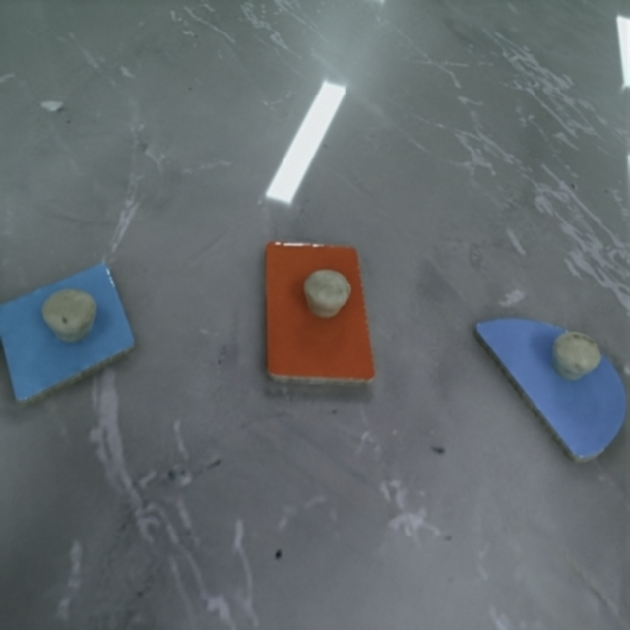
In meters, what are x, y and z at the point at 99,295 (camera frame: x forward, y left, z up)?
(0.196, 0.060, 0.005)

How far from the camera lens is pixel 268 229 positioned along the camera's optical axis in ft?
0.758

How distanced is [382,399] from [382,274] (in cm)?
5.0

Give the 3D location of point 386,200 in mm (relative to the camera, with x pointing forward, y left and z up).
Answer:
(252, -25, 41)

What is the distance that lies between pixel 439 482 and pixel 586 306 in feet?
0.294

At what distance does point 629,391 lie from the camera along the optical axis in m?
0.206

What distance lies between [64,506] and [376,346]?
0.093m

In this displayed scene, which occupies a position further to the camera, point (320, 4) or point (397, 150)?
point (320, 4)

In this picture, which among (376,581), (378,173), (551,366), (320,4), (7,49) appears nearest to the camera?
(376,581)

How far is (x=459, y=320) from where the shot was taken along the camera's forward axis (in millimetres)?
216

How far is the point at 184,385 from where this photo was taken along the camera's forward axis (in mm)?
184

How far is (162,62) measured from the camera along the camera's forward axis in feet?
0.963

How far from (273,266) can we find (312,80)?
0.403 ft

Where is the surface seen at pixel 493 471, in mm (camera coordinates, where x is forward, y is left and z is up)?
(180, -46, -40)

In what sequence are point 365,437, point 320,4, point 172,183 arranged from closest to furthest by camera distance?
point 365,437 → point 172,183 → point 320,4

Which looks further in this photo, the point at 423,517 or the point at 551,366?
the point at 551,366

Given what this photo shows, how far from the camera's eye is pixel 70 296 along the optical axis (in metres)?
0.180

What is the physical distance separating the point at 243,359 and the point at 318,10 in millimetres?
227

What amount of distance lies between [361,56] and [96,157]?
14.0 cm

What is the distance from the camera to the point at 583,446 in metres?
0.185

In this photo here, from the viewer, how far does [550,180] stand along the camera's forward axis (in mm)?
276

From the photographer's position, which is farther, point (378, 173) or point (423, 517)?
point (378, 173)

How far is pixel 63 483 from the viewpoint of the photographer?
0.161 metres
